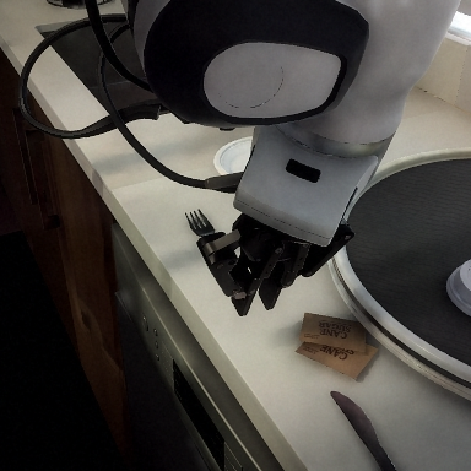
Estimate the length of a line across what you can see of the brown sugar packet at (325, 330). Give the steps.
Physical size ≈ 6.0 cm
Edge pixels: (301, 326), (365, 337)
Size in the image = √((365 - 301)² + (337 - 326)²) = 65 px
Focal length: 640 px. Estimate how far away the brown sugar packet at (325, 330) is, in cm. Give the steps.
Depth = focal length × physical size / size in the image = 640 × 6.0 / 65 = 59.1 cm
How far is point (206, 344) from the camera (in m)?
0.63
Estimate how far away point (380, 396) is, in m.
0.55
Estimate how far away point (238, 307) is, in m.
0.56
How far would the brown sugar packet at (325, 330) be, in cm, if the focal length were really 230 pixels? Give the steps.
Depth = focal length × physical size / size in the image = 230 × 6.0 / 65 = 21.2 cm
